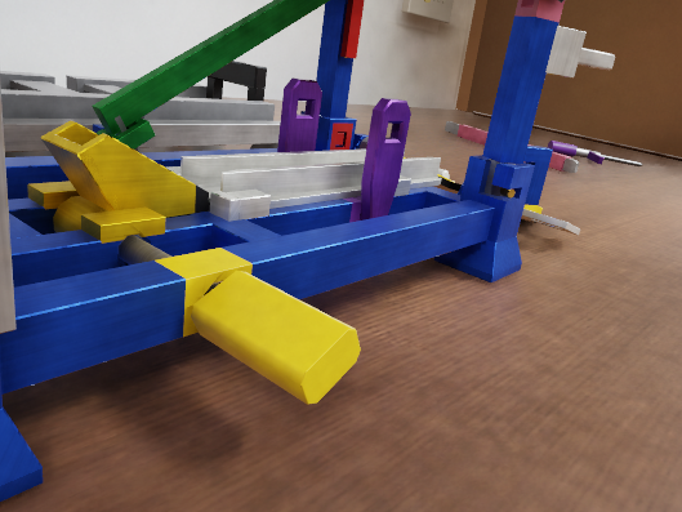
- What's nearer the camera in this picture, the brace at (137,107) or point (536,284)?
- the brace at (137,107)
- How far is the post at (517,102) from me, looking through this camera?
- 21.8 centimetres
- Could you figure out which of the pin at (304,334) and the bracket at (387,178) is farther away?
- the bracket
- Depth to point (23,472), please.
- 9.9 centimetres
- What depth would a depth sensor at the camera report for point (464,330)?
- 18.7 centimetres
